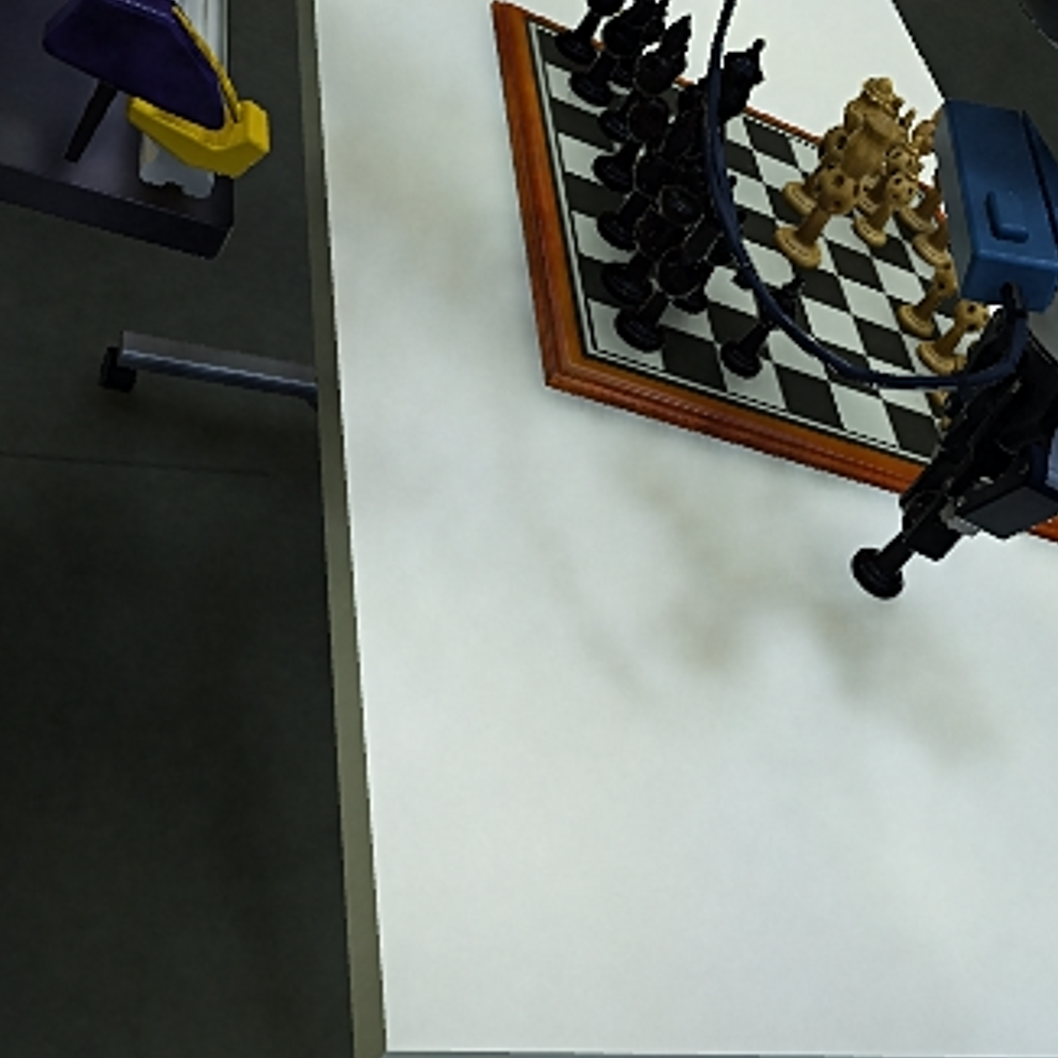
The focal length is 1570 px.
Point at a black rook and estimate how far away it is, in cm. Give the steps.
Location: (647, 319)
Edge pixels: (629, 346), (709, 214)
Size in the image = √((709 - 629)² + (346 - 214)²) = 154 px
Actual size ≈ 8.4 cm
Distance from the camera = focal length × actual size / size in the image = 1570 × 8.4 / 154 = 85.6 cm
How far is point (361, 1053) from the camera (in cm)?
51.9
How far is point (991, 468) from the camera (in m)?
0.726
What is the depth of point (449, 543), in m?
0.678
